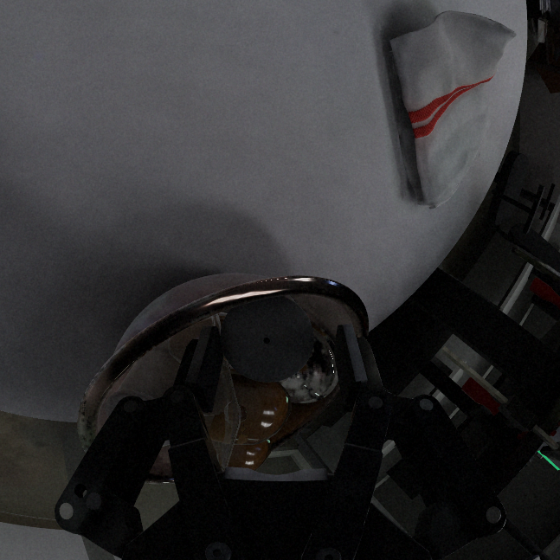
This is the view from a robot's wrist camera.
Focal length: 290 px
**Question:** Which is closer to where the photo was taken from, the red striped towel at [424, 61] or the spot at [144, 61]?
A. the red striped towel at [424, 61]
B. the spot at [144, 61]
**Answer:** B

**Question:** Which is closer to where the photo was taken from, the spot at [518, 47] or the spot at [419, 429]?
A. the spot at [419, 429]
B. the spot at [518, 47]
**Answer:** A

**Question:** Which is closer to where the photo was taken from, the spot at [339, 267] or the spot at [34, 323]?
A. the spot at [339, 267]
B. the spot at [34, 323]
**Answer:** B

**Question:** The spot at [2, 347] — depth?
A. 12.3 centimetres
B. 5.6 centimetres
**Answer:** A

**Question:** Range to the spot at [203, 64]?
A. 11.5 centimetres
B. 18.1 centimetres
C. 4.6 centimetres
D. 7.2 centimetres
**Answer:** A

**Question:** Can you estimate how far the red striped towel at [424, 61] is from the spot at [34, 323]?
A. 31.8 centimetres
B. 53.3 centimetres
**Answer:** A

